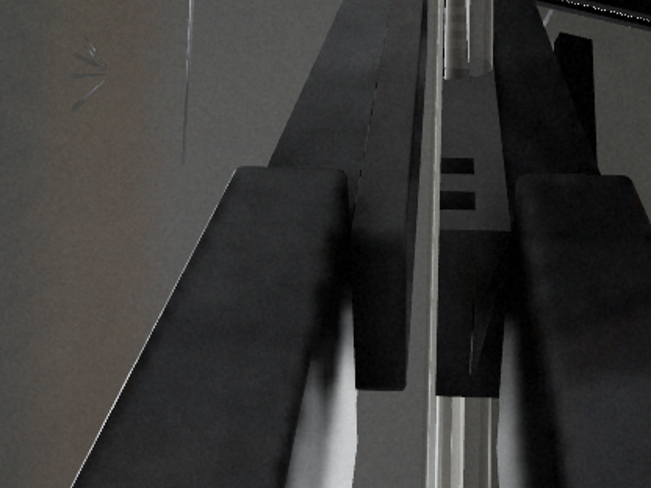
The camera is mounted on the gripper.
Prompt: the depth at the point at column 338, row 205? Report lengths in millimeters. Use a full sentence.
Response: The point at column 338, row 205 sits 43 millimetres from the camera.

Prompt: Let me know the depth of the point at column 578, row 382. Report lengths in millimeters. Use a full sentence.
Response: The point at column 578, row 382 lies at roughly 31 millimetres from the camera.

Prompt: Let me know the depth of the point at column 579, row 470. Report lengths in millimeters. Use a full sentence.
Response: The point at column 579, row 470 sits 28 millimetres from the camera.

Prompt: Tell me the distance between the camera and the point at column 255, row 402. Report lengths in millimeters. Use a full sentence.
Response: The distance between the camera and the point at column 255, row 402 comes out to 32 millimetres.

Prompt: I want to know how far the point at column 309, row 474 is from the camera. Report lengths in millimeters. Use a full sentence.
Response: From the viewpoint of this photo, the point at column 309, row 474 is 35 millimetres away.

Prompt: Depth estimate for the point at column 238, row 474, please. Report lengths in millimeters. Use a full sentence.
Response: The point at column 238, row 474 appears at a camera distance of 29 millimetres.

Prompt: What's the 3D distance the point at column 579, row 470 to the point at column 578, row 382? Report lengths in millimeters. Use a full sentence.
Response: Measured point to point, the point at column 579, row 470 and the point at column 578, row 382 are 4 millimetres apart.

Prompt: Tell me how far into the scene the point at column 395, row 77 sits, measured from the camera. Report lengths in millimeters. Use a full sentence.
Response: The camera sees the point at column 395, row 77 at a depth of 64 millimetres.

